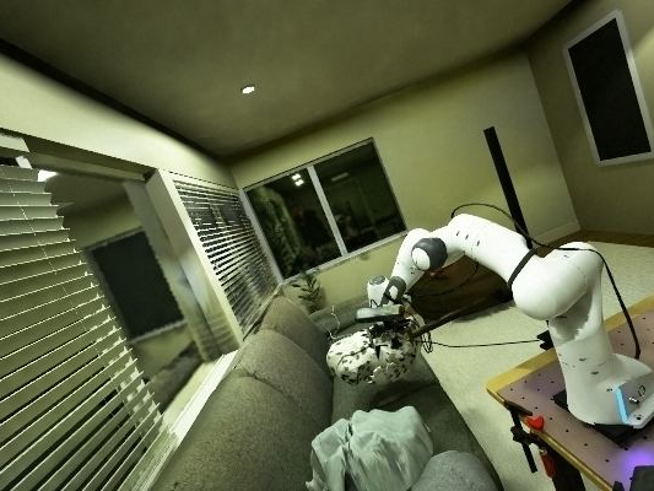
[request] How far would I have to move to get from the spot at pixel (10, 173) to the spot at pixel (227, 341) in a straight line, in feet?
[reply] 4.6 feet.
[request] Between the spot at pixel (136, 4) and the spot at pixel (185, 25), how far is it, in feet?
[reply] 0.8 feet.
[request] Is the spot at pixel (227, 341) more than 20 feet from where the picture was taken? Return a boolean.
[reply] False
[request] Is distance camera to the spot at pixel (10, 173) smaller than 2 feet? Return a boolean.
[reply] False
[request] depth of the spot at pixel (349, 309)
[feet]
[reply] 9.7 feet.
[request] If you stretched a string from the spot at pixel (180, 12) straight to the spot at pixel (349, 309), how long would it be, in feet?
[reply] 7.6 feet.
[request] What distance is the spot at pixel (136, 4) from the camera at, in feet?
[reply] 4.3 feet.
[request] Where along the depth axis is the spot at pixel (180, 12), counting from the camera, in feet?
[reply] 4.7 feet.
